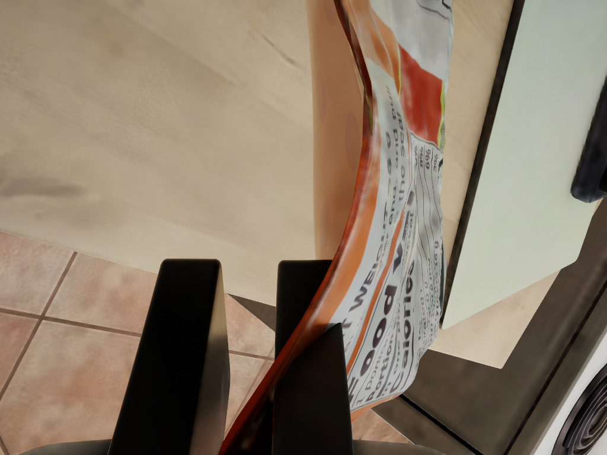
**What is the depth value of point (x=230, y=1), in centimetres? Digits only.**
29.3

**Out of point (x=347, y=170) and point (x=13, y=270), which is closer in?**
point (x=347, y=170)

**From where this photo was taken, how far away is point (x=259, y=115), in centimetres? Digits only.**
33.1

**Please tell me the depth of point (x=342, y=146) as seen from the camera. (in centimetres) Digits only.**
8.7

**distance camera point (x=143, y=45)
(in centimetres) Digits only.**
27.6

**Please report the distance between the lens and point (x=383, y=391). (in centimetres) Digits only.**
10.5

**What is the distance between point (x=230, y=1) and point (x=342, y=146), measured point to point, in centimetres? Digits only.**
22.5

